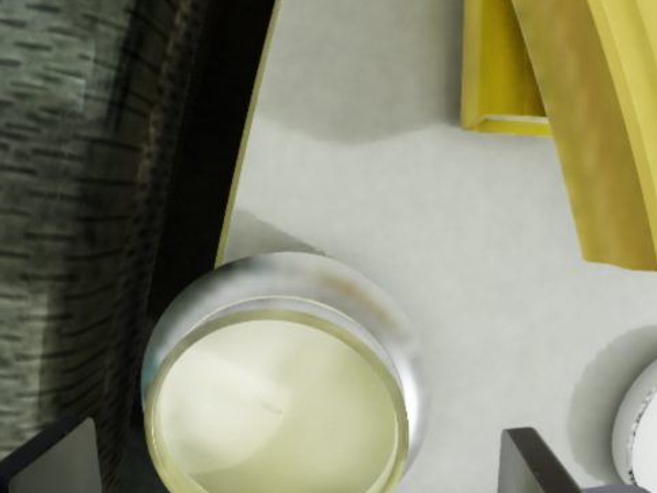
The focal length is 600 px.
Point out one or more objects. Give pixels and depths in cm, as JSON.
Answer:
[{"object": "round container", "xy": [274, 429], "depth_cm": 14.8}]

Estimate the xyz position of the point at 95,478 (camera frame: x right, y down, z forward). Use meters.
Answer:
(-0.051, 0.053, 0.121)

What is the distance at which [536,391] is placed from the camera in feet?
0.64

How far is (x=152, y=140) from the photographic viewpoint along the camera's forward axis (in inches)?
12.56

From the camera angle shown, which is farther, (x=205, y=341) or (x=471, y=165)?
(x=471, y=165)

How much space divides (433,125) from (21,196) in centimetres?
17.3

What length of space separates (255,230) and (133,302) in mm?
186

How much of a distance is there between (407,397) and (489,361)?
5.7 centimetres

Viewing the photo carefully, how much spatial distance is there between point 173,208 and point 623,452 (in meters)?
0.54

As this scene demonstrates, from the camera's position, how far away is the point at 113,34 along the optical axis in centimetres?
24.6

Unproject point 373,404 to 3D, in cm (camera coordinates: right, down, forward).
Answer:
(1.1, 4.0, 14.6)

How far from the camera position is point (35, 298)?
0.24 metres

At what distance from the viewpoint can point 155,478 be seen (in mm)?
666

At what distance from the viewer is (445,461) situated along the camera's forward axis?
19.6 centimetres

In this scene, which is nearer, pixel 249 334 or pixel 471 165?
pixel 249 334

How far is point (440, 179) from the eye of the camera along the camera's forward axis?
7.40 inches

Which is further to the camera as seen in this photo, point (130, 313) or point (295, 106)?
point (130, 313)

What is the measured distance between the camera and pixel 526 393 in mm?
194
